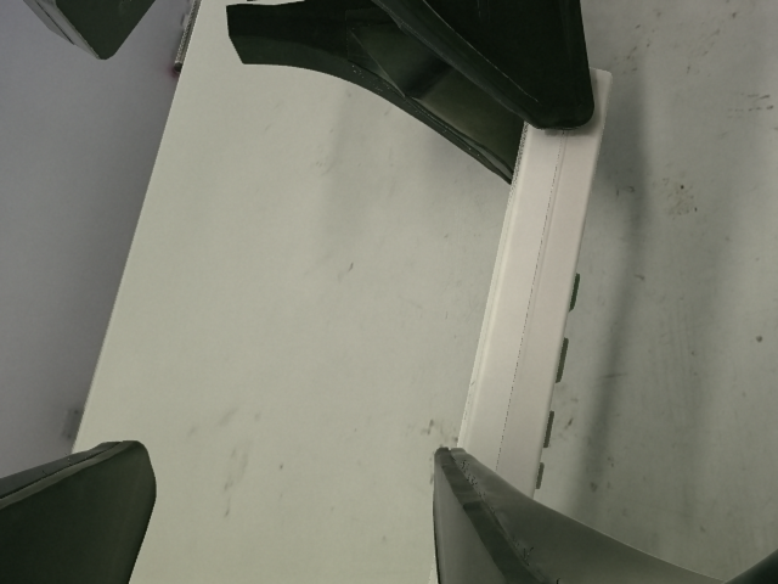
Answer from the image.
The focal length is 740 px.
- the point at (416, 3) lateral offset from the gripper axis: 2.4 cm right.
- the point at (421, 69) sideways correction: 2.8 cm right.
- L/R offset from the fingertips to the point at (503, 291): 4.6 cm right.
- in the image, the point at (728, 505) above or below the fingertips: Below.
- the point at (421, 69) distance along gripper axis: 15.1 cm.
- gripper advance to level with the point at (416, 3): 11.0 cm.
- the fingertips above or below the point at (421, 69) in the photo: Below.
